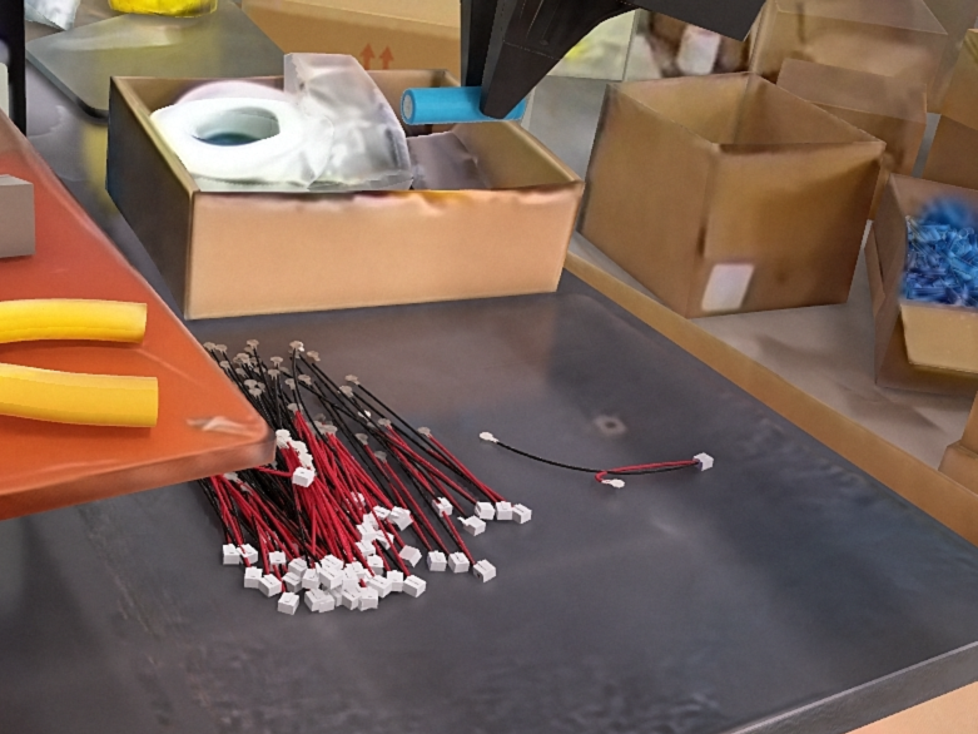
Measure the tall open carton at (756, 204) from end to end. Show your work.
Actual span ≈ 44.7 cm
Endpoints: (588, 162), (863, 231)
Span in the image = √((863 - 588)² + (231 - 162)²) = 284 px
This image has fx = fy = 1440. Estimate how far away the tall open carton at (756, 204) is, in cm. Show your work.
Distance = focal length · actual span / span in the image = 1440 · 44.7 / 284 = 226.6 cm
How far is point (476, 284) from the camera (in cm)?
59.2
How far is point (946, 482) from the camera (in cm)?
105.3
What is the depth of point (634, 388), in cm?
54.4
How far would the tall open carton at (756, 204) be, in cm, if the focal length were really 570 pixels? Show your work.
Distance = focal length · actual span / span in the image = 570 · 44.7 / 284 = 89.7 cm
